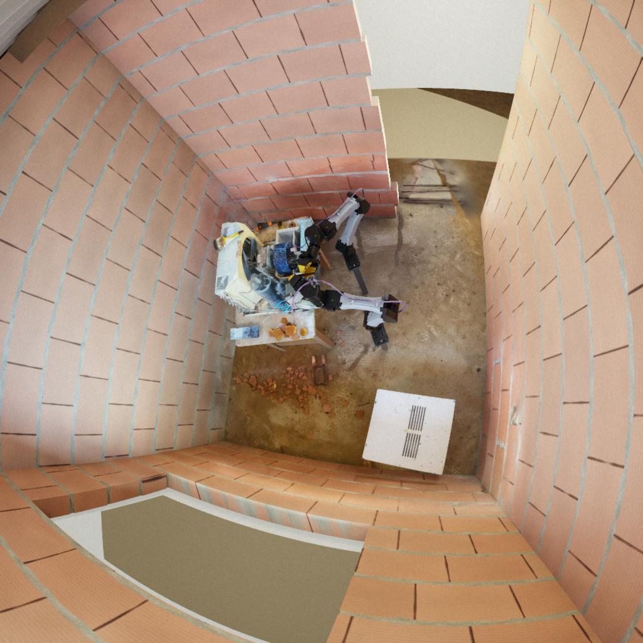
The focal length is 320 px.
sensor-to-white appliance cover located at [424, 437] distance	1.84 m
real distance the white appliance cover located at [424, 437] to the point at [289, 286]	1.21 m
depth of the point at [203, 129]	1.69 m
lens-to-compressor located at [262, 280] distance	1.66 m
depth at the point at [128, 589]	0.49 m
